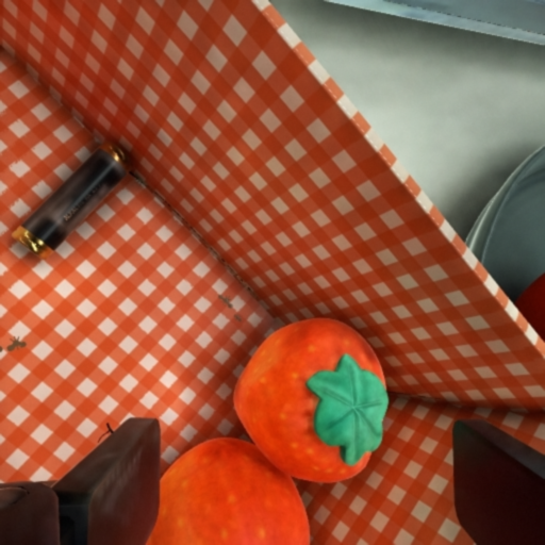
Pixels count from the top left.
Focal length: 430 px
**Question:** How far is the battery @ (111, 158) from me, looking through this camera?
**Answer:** 16.3 cm

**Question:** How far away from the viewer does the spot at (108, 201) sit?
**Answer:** 17.3 cm

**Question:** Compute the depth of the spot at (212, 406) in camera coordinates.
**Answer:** 18.1 cm

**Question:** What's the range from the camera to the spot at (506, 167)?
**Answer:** 26.6 cm

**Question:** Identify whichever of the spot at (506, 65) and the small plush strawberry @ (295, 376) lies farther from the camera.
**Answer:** the spot at (506, 65)

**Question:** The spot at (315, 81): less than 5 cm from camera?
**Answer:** no

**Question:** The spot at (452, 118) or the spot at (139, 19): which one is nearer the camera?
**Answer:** the spot at (139, 19)

